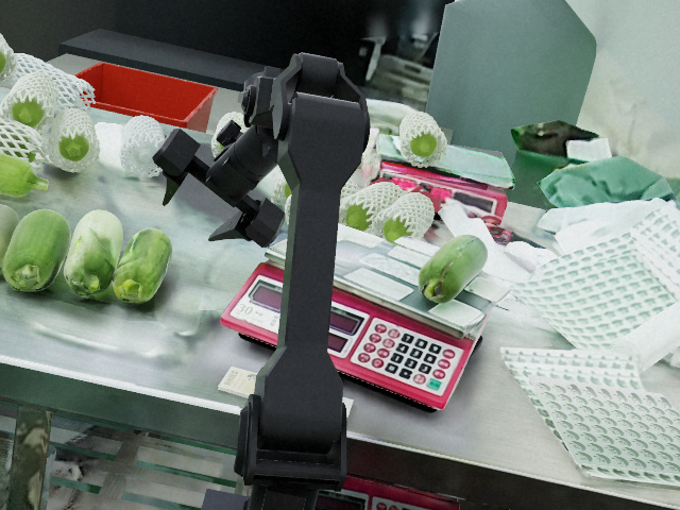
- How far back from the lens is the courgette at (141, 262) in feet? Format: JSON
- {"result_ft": 4.1}
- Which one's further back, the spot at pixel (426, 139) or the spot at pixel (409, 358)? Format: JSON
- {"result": "spot at pixel (426, 139)"}
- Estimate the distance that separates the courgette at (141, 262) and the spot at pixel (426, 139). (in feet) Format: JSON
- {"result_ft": 2.6}
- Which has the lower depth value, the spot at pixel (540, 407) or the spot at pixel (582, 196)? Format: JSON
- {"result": "spot at pixel (540, 407)"}
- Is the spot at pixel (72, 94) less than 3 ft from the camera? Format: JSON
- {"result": false}
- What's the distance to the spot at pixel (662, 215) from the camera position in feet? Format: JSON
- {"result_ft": 5.5}
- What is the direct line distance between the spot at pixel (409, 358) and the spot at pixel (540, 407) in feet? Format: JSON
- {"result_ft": 0.7}
